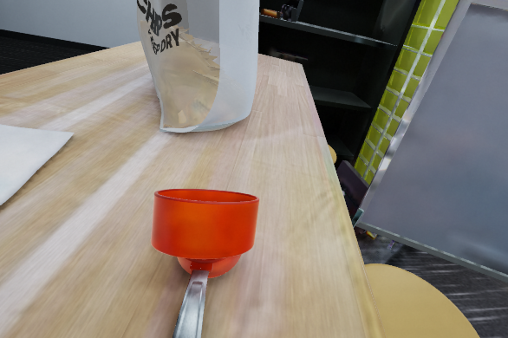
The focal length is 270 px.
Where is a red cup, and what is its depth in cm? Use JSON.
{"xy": [196, 217], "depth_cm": 15.8}
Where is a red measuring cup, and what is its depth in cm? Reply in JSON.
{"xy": [196, 290], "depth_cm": 18.5}
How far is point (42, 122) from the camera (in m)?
0.36
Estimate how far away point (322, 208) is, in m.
0.34
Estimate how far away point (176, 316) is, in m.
0.19
